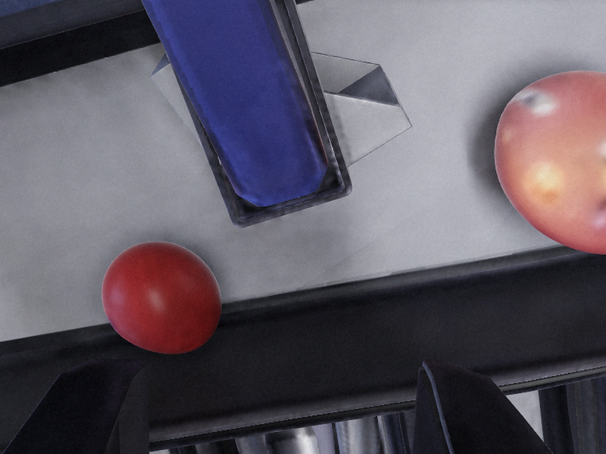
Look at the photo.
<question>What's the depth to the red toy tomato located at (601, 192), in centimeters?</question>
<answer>18</answer>
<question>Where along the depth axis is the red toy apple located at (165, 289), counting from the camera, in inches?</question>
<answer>8</answer>
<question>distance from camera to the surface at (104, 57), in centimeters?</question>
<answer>21</answer>
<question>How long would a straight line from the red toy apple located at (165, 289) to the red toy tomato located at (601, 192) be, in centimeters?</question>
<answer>10</answer>
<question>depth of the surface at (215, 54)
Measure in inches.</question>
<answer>6</answer>
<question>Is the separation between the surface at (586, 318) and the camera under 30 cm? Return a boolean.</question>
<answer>true</answer>
